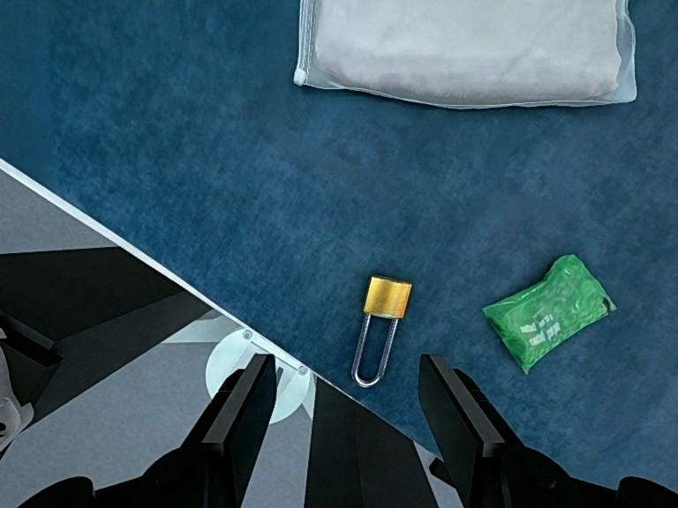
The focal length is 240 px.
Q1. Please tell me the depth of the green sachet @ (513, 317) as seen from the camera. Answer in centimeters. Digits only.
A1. 22.2

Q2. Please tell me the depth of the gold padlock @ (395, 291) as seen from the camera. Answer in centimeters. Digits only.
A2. 21.4

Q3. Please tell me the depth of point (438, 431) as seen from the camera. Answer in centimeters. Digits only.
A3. 7.6

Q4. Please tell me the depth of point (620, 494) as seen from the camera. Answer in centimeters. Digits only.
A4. 4.5

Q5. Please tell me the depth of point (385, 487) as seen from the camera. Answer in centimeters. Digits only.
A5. 31.2

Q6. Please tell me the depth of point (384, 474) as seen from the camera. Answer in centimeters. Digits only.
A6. 33.1

